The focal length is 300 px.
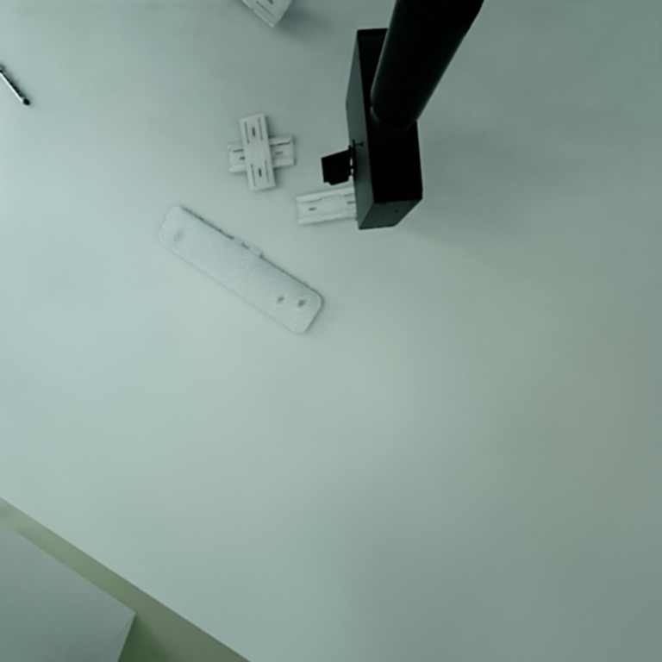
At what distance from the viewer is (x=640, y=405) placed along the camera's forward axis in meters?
0.403

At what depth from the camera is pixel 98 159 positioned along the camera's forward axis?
0.527m

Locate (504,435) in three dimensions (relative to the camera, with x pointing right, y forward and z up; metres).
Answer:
(0.257, 0.441, -0.155)

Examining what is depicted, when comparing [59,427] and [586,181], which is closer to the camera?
[586,181]

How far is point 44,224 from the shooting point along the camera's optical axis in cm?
56.4

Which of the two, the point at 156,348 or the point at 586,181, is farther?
the point at 156,348

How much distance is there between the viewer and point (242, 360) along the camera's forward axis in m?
0.512

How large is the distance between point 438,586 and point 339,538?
0.569 ft

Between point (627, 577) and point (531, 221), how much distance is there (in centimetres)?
52.7

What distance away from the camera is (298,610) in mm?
540

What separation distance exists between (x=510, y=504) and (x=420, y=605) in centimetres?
23.4

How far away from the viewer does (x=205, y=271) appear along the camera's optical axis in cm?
50.0

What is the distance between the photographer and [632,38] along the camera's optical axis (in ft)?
1.199

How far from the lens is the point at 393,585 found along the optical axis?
499 millimetres

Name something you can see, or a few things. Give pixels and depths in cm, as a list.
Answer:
- long white strip (219, 263): 49.4 cm
- white slotted plate (334, 200): 45.2 cm

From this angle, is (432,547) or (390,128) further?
(432,547)

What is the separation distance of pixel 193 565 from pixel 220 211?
661mm

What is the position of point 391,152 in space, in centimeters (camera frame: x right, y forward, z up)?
(5.2, 25.2, 15.2)
